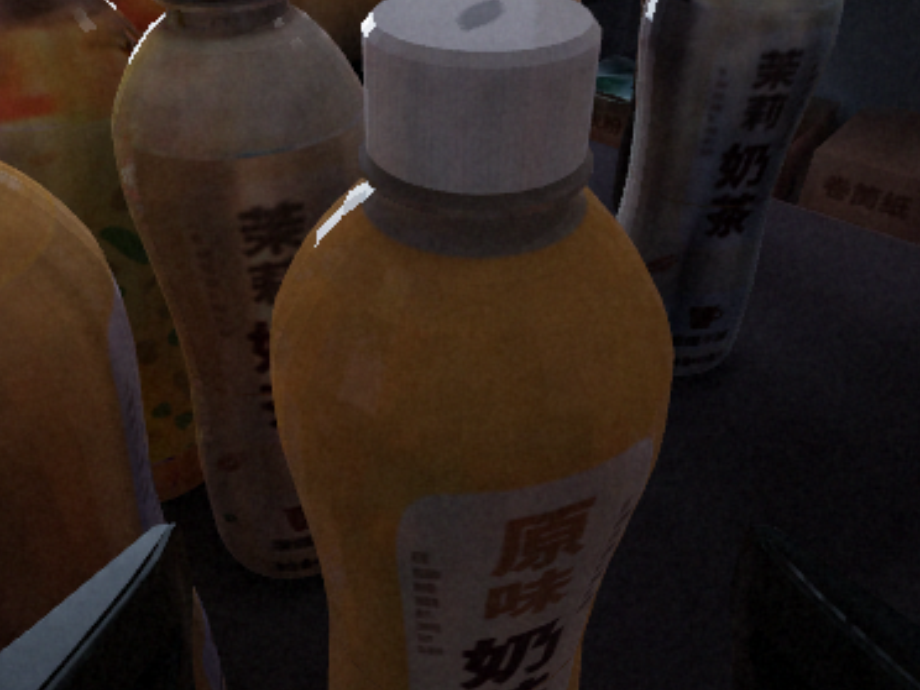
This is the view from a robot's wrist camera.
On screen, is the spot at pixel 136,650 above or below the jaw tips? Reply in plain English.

The spot at pixel 136,650 appears below the jaw tips in the frame.

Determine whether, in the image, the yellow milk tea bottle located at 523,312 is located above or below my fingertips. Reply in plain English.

In the image, the yellow milk tea bottle located at 523,312 is above the fingertips.

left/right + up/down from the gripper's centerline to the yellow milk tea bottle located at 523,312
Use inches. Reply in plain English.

Before approaching the yellow milk tea bottle located at 523,312, the arm must first move 0.3in to the right and 1.1in up.

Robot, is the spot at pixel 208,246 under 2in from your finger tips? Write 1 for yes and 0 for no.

0

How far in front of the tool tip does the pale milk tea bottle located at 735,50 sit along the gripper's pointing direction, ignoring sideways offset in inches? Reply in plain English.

Depth-wise, along the approach, the pale milk tea bottle located at 735,50 lies in front of the fingers by 7.7in.

